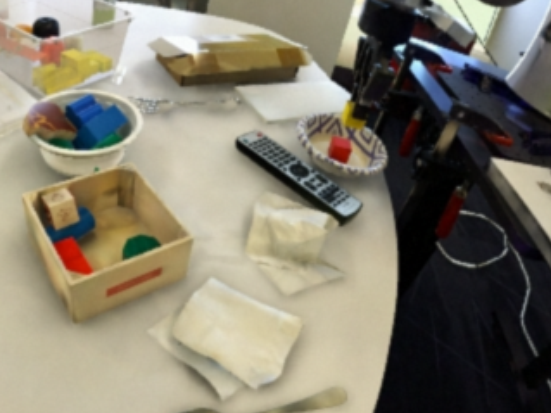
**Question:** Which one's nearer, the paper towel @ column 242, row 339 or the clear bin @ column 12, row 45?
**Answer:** The paper towel

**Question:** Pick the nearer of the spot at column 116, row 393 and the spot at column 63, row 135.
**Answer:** The spot at column 116, row 393

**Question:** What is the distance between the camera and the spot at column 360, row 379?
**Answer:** Approximately 44.2 centimeters

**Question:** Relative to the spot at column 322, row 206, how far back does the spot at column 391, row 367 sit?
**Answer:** Approximately 75.9 centimeters

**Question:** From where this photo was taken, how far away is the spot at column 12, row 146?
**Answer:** Approximately 55.9 centimeters

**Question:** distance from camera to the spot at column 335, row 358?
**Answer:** Approximately 45.4 centimeters

